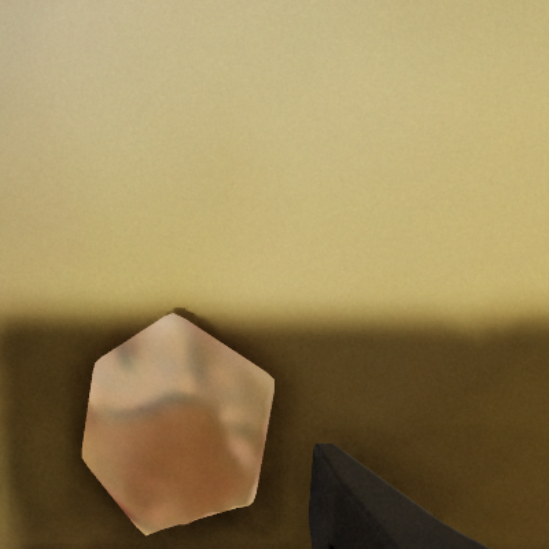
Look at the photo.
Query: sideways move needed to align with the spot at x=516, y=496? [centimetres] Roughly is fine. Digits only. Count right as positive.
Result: 6
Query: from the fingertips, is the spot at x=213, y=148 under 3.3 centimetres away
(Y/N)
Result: N.
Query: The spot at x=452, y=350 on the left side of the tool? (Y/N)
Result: N.
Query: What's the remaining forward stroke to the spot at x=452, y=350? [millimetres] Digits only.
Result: 9
